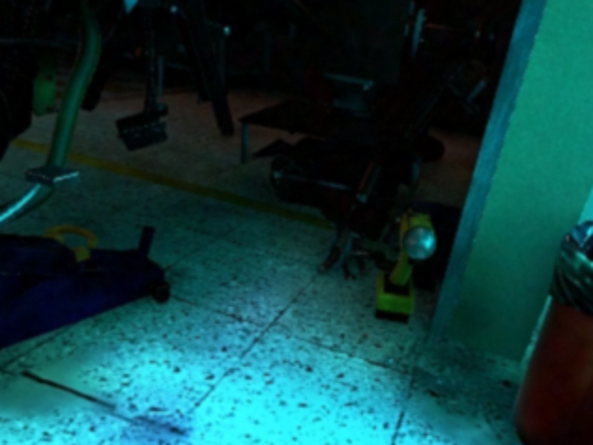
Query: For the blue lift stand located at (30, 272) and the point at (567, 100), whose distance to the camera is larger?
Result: The blue lift stand located at (30, 272).
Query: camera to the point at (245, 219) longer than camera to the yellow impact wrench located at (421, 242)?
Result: Yes.
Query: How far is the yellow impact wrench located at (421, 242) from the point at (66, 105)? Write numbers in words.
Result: Sixty-four centimetres.
